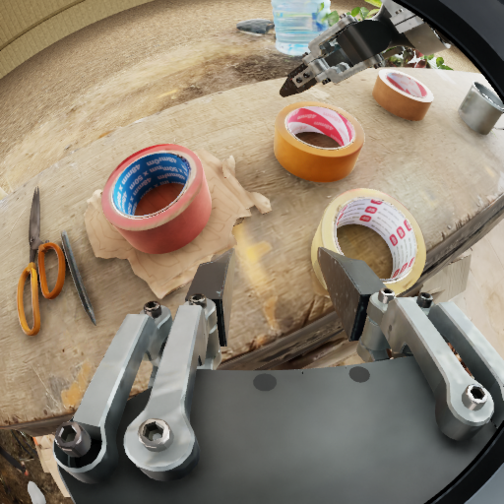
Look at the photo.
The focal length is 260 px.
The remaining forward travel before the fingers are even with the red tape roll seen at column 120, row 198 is 103 millimeters.
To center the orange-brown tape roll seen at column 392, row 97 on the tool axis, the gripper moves 207 millimeters to the right and 155 millimeters up.
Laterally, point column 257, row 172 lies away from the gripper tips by 7 millimeters to the left.
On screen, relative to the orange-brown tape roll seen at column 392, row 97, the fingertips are lower.
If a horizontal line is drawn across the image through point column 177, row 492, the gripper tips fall above it.
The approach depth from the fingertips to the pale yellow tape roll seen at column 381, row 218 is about 99 millimeters.
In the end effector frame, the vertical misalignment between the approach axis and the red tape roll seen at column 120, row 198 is 14 millimeters up.
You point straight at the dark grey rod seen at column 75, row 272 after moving 202 millimeters to the left and 56 millimeters down.
